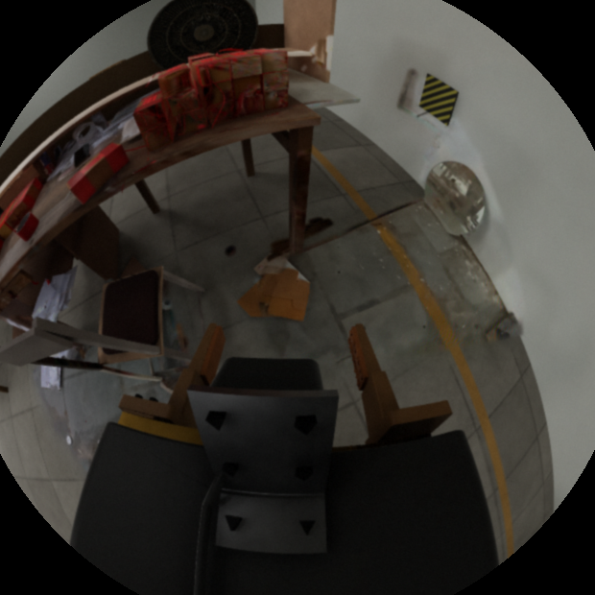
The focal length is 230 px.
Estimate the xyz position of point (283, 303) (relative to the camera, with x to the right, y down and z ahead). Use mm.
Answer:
(-68, 30, 1122)

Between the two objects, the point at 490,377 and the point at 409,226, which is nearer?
the point at 490,377

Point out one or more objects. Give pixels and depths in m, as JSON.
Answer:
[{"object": "red taped box", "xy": [89, 175], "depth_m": 0.364}, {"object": "flat orange-brown sheet", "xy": [280, 290], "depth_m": 1.148}, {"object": "chair", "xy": [63, 337], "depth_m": 0.242}]

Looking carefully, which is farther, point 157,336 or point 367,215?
point 367,215

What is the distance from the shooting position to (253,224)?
4.318 ft

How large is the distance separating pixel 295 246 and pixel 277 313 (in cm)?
35.5

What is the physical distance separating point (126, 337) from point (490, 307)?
1911mm

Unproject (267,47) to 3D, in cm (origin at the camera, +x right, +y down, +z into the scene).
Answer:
(-16.3, -137.4, 71.3)

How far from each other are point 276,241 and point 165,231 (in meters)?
0.757

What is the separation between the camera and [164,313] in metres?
1.087

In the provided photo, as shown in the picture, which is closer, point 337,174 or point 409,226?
point 409,226

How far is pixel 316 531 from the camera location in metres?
0.035

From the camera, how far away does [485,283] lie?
1.223 m

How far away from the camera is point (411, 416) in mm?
67

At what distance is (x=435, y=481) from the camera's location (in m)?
0.044

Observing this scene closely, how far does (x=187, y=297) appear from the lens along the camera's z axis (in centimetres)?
112.4

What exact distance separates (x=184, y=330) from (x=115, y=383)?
54.1cm

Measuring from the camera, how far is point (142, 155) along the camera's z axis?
46.0cm
